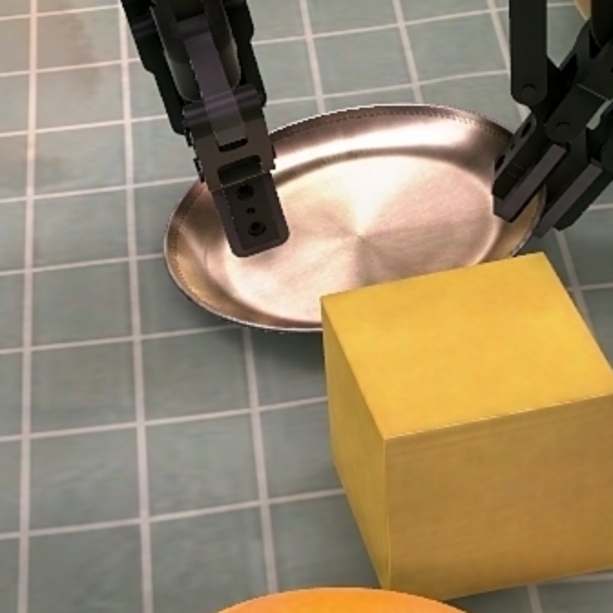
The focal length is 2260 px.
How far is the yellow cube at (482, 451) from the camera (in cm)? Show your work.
True span ≈ 9.6 cm
Edge pixels: (448, 270), (508, 587)
Apparent span = √((508 − 448)² + (587 − 270)²) = 323 px
Distance from the camera = focal length × true span ÷ apparent span = 2260 × 9.6 ÷ 323 = 67.2 cm
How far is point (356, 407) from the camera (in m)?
0.656
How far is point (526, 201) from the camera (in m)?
0.778
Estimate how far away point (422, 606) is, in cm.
52.5
